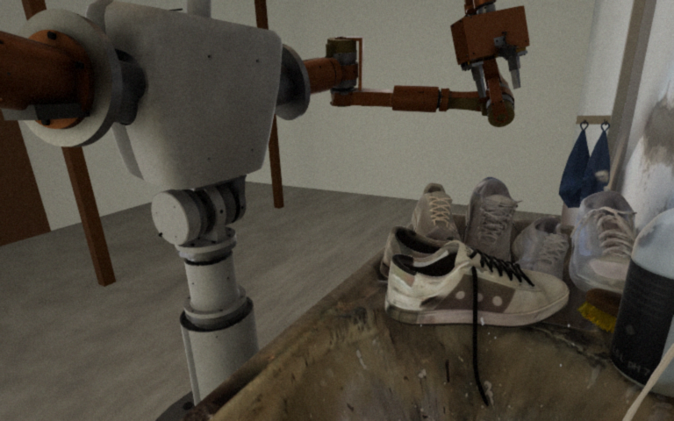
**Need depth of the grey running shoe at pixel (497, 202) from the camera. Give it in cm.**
Roughly 84.4 cm.

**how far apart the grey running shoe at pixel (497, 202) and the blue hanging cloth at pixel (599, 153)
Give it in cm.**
Roughly 51.5 cm.

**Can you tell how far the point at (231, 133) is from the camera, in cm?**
Roughly 64.3 cm.

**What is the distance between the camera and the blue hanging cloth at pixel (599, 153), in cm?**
Roughly 109.4 cm.

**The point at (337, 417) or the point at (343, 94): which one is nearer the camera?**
The point at (337, 417).

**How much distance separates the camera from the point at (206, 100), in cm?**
Roughly 57.4 cm.

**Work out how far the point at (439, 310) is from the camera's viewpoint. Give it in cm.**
Roughly 55.1 cm.

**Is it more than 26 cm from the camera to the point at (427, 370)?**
Yes.

